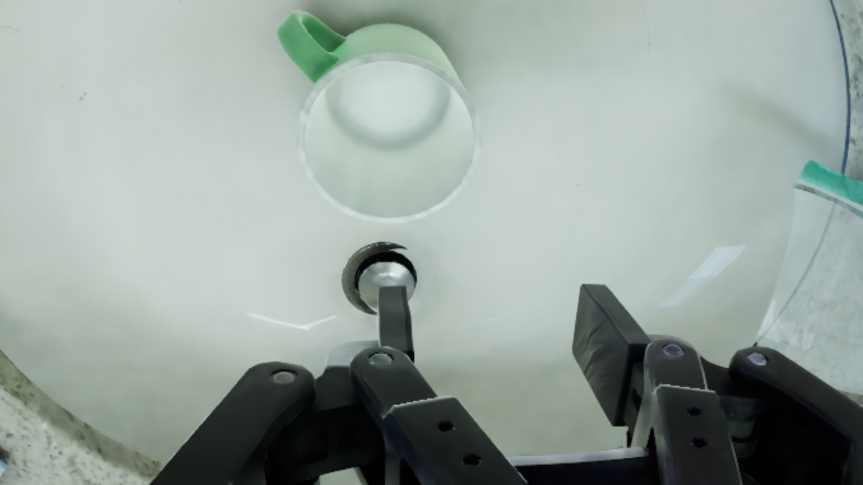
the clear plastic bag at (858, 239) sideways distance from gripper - right: 0.179 m
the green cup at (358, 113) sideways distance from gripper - left: 0.038 m
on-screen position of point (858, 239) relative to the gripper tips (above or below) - above
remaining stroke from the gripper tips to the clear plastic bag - 0.058 m
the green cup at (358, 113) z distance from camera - 0.344 m
